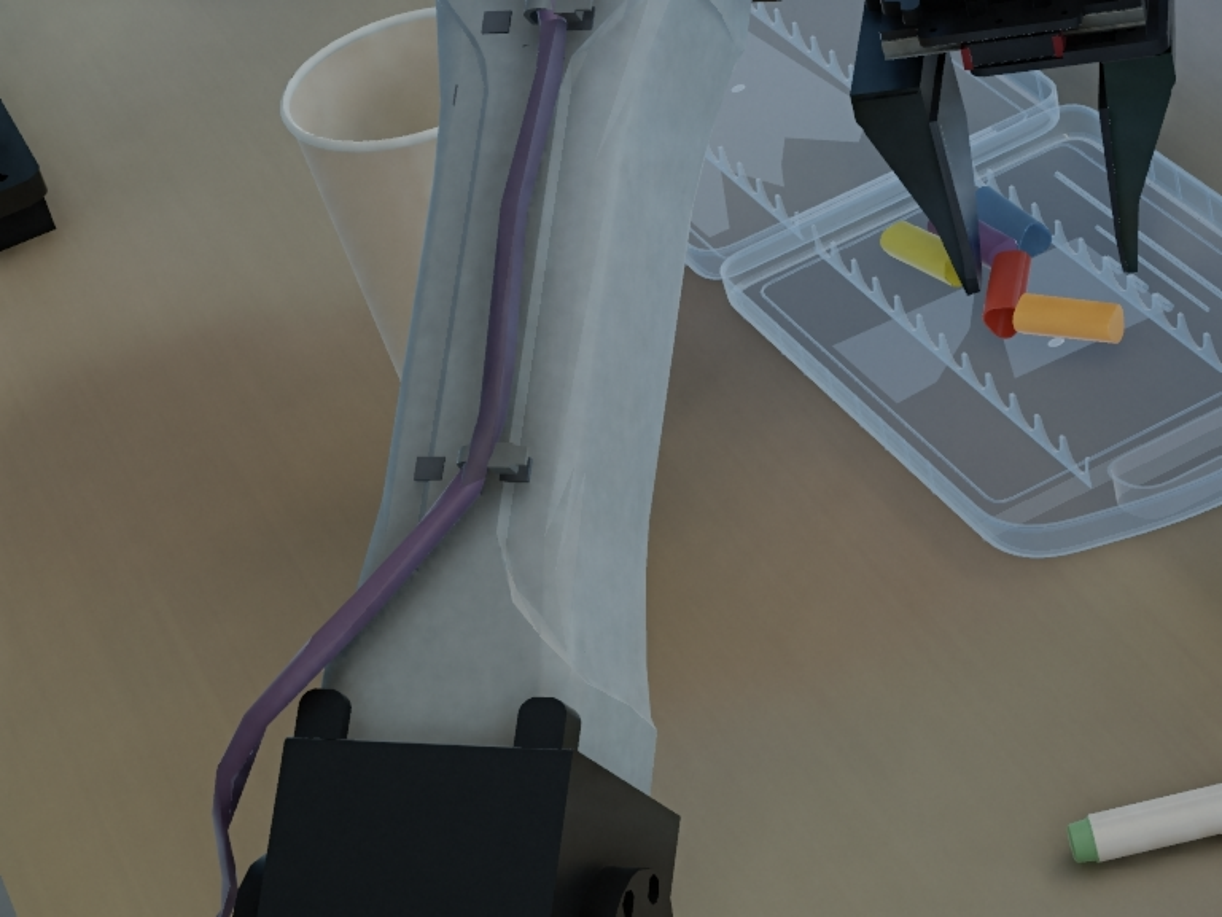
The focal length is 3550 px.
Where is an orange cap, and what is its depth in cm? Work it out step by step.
Pixel: (1047, 314)
Edge pixels: (1013, 312), (1123, 323)
Span in pixels = √((1123 - 1013)² + (323 - 312)²) = 111 px
True span ≈ 3.4 cm
Distance = focal length × true span / span in pixels = 3550 × 3.4 / 111 = 108.7 cm
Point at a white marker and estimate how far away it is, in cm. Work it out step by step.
Pixel: (1167, 815)
Edge pixels: (1142, 802), (1153, 848)
Span in pixels = √((1153 - 1142)² + (848 - 802)²) = 47 px
True span ≈ 1.2 cm
Distance = focal length × true span / span in pixels = 3550 × 1.2 / 47 = 90.6 cm
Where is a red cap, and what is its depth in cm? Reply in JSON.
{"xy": [1001, 312], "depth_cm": 112.2}
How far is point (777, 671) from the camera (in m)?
1.009
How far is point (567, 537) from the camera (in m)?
0.743
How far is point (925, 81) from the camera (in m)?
1.096
